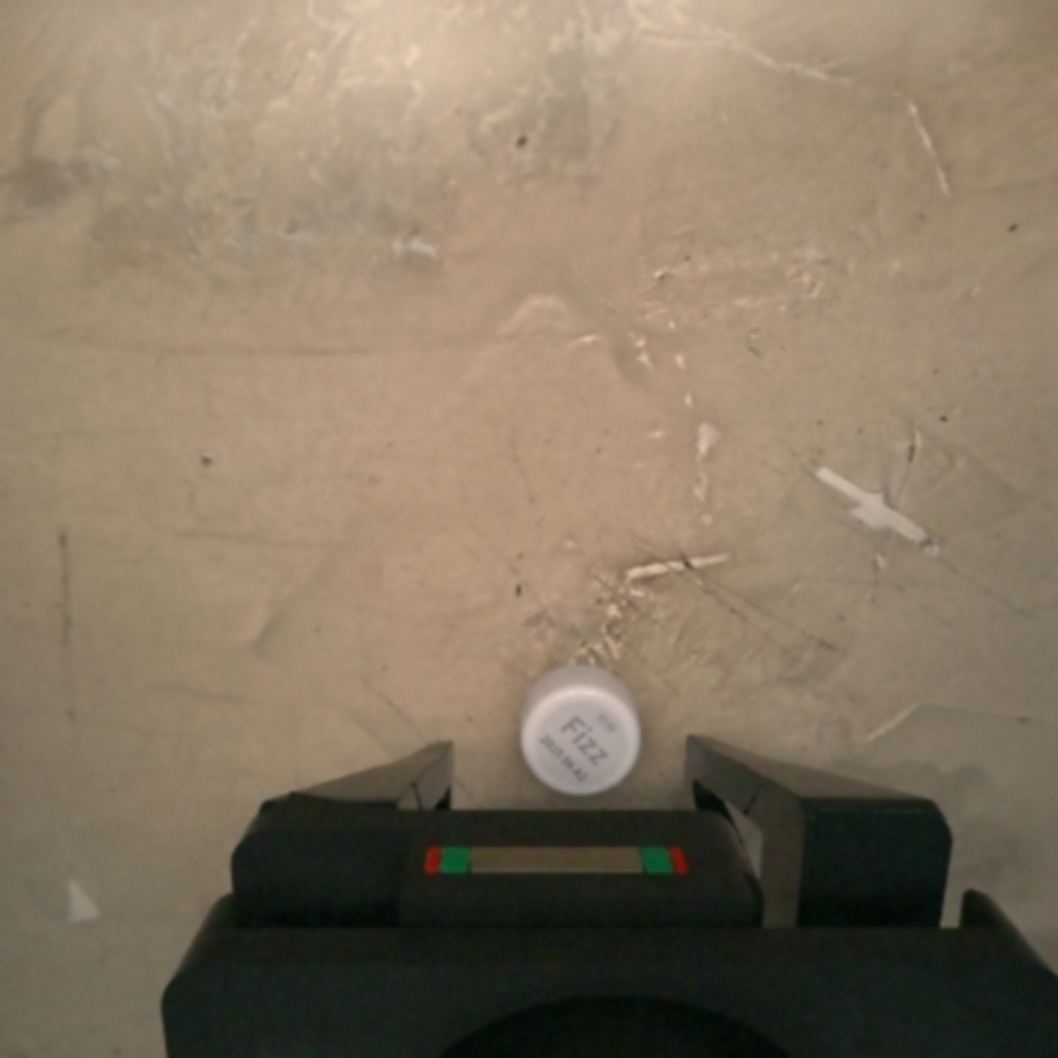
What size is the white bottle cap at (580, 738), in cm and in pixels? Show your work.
Physical size: about 3.2 cm
Opposite edges: (580, 665), (580, 795)
Size in the image = 795 - 665 = 130 px
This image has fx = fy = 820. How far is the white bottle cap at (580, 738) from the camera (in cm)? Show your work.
Depth = focal length * physical size / size in the image = 820 * 3.2 / 130 = 20.2 cm
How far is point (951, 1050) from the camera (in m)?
0.09
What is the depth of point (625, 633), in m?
0.21
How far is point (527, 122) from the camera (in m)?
0.19
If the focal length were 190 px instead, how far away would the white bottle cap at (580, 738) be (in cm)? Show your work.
Depth = focal length * physical size / size in the image = 190 * 3.2 / 130 = 4.7 cm
